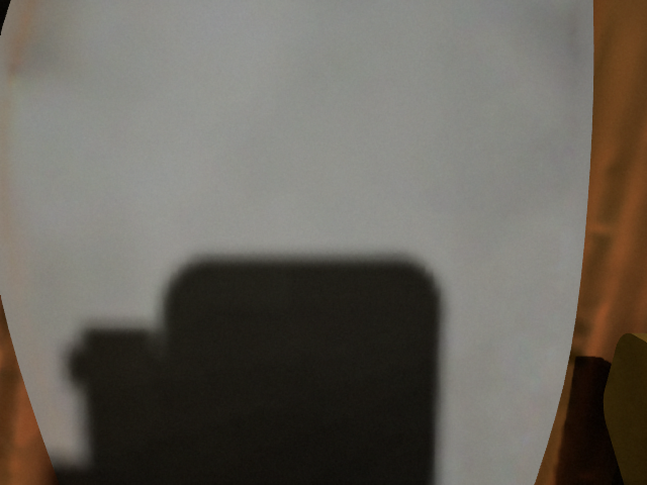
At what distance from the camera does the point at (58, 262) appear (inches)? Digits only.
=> 3.7
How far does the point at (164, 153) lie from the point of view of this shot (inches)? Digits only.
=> 3.6
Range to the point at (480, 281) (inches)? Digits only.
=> 3.7
